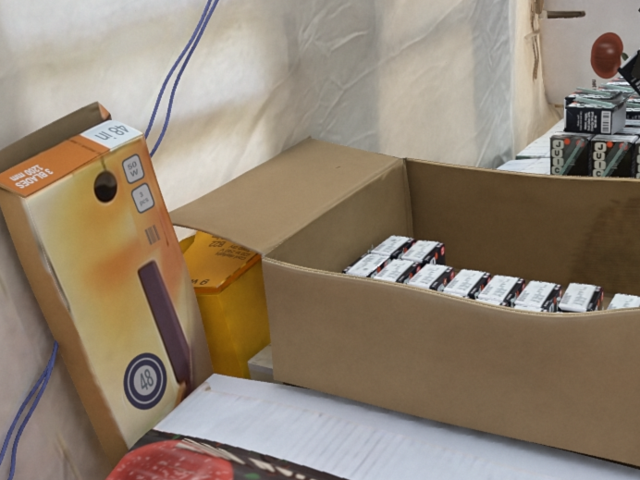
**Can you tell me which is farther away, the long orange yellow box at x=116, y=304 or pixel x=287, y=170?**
Pixel x=287, y=170 is more distant.

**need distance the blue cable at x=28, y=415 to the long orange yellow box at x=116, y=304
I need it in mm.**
The distance is about 112mm.

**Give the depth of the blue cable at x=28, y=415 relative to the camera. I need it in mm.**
636mm.

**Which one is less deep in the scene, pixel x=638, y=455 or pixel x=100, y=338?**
I'd say pixel x=638, y=455.

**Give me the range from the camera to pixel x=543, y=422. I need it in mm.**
Around 553mm.

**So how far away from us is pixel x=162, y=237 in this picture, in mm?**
It's roughly 711mm from the lens.

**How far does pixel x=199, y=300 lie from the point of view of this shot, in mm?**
It's 768mm away.

